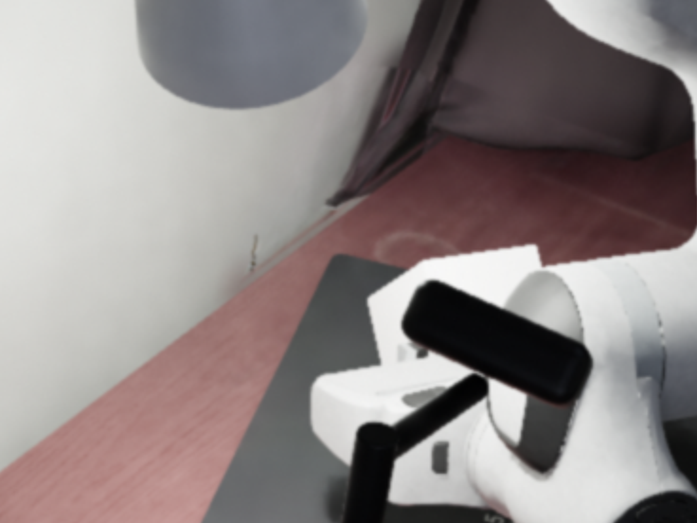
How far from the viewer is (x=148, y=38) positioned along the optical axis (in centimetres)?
86.8

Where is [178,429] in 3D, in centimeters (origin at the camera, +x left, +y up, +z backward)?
(11.8, -11.7, -132.7)

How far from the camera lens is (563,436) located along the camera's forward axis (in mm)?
1010

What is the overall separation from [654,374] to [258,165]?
55.9 cm

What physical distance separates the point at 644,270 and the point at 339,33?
0.26 meters

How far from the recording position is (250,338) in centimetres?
143.7

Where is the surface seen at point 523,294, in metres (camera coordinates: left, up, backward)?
(-0.095, -0.018, -1.025)

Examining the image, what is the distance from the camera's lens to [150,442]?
1.31m

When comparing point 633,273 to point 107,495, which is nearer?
point 633,273

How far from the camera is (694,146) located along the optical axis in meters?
1.83

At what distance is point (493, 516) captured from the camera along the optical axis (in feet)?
4.22

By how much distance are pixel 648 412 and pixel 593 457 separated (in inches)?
1.51

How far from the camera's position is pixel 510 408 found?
1029 millimetres

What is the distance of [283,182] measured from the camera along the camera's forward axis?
1549 millimetres

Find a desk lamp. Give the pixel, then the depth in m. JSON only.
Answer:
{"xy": [266, 6], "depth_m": 0.841}

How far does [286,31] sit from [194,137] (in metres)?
0.55
